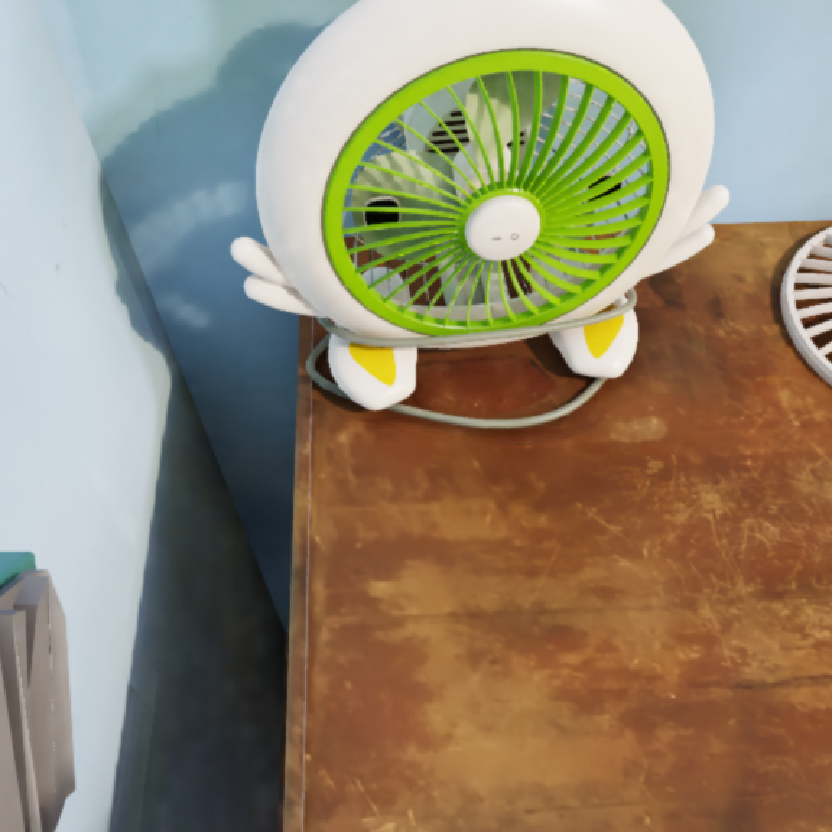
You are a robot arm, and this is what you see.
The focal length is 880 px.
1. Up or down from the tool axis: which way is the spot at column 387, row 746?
down
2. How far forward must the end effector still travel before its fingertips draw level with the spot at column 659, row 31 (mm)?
369
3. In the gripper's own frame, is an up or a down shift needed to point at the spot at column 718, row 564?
down
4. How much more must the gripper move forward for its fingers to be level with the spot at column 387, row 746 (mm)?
309
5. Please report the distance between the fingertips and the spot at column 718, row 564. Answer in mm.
440
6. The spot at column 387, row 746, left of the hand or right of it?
left
